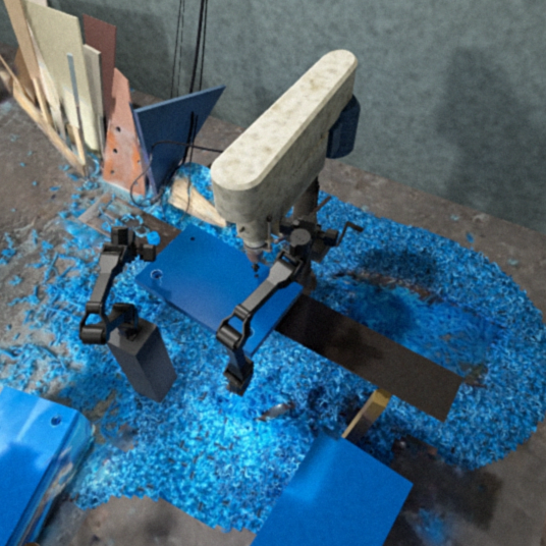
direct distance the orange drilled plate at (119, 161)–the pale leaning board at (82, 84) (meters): 0.45
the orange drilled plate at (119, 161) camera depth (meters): 2.89
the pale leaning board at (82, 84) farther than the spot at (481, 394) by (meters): 0.44
